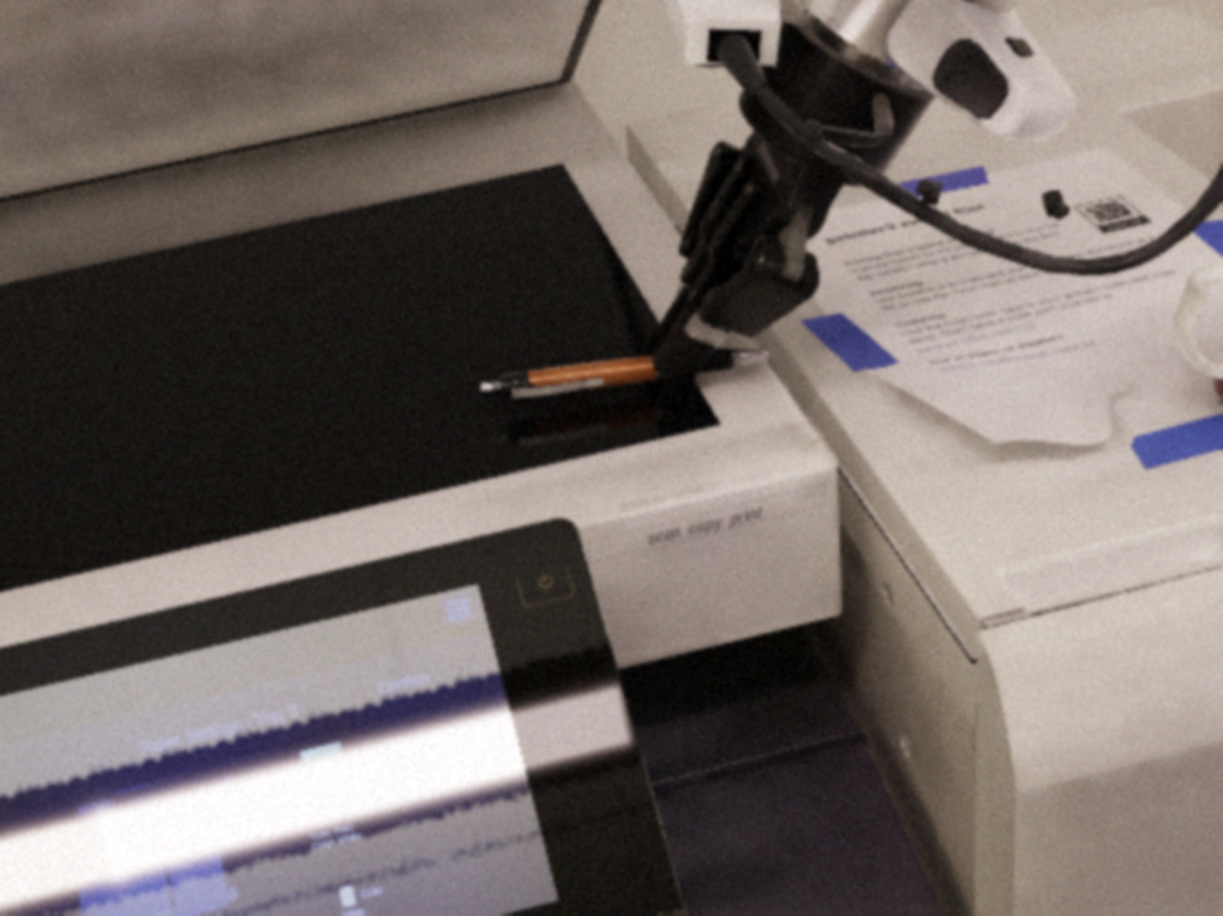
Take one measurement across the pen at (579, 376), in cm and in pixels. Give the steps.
Physical size ≈ 8.3 cm
Edge pixels: (481, 389), (653, 367)
Size in pixels = sqrt((653 - 481)^2 + (389 - 367)^2) = 173 px
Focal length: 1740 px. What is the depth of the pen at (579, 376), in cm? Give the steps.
Depth = focal length * physical size / size in pixels = 1740 * 8.3 / 173 = 83.5 cm
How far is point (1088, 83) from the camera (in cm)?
109.7
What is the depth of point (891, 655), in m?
0.84
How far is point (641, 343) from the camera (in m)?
0.89
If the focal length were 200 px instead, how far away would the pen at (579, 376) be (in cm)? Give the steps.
Depth = focal length * physical size / size in pixels = 200 * 8.3 / 173 = 9.6 cm
